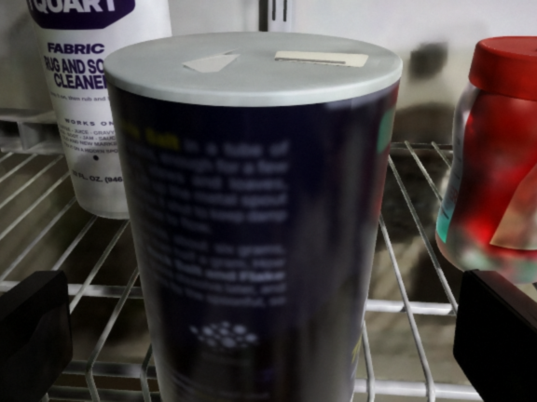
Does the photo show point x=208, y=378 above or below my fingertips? Point x=208, y=378 appears below the fingertips in the photo.
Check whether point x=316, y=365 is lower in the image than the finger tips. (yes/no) Yes.
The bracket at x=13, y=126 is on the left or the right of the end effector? Looks like left.
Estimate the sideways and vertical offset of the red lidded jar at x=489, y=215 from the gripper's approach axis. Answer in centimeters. You'd move 11.3 cm to the right and 1.2 cm down.
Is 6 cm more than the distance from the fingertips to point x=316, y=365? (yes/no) Yes.
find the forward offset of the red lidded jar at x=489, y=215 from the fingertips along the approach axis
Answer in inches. 4.5 in along the approach axis.
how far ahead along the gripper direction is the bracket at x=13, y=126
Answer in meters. Close to 0.342 m.
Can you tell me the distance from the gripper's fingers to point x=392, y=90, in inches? roughly 2.4 in
